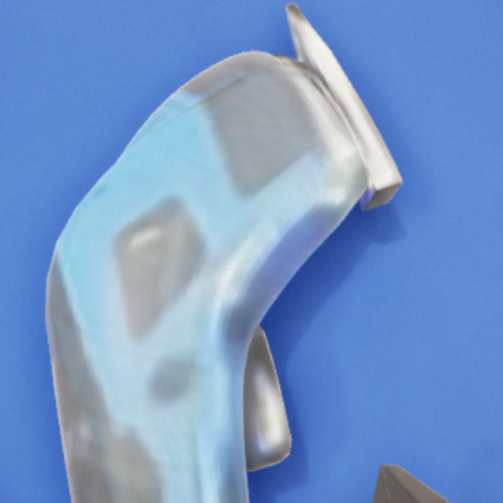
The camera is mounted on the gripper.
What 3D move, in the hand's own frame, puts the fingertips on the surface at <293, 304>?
0.031 meters right, 0.006 meters up and 0.065 meters forward
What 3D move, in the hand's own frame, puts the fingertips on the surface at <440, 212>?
0.075 meters right, 0.026 meters up and 0.085 meters forward
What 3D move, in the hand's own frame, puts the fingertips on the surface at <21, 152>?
0.047 meters left, 0.039 meters up and 0.099 meters forward
